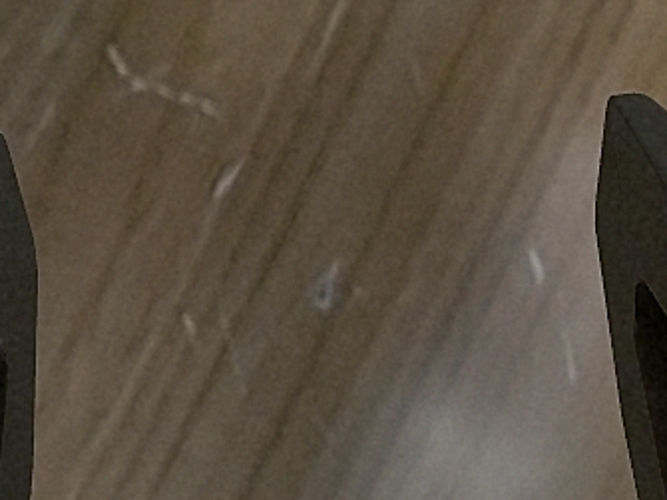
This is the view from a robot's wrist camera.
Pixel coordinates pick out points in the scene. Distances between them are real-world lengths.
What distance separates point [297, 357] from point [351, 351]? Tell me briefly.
Around 0.9 centimetres.
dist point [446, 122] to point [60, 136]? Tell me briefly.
About 6.4 centimetres.
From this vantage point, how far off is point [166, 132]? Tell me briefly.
Somewhere near 24.2 centimetres.
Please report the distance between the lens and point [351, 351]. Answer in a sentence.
That's 24.3 centimetres.
